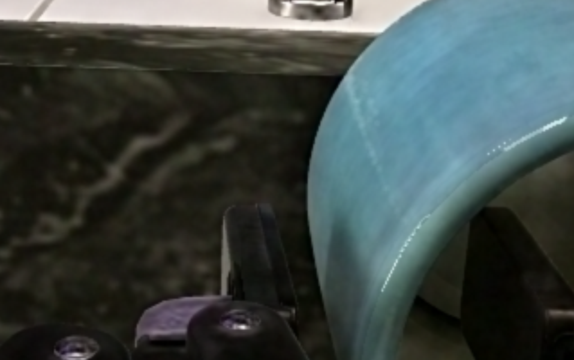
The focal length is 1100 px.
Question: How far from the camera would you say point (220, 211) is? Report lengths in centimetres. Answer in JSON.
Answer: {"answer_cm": 23}

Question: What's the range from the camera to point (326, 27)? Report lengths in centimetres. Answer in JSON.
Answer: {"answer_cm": 29}

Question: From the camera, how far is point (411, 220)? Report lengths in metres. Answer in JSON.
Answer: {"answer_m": 0.14}

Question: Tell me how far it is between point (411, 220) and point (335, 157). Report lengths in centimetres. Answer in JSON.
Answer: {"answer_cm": 5}

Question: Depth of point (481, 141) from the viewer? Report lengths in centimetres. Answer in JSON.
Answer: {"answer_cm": 14}

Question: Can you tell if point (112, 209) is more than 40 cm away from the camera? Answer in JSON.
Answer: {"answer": false}

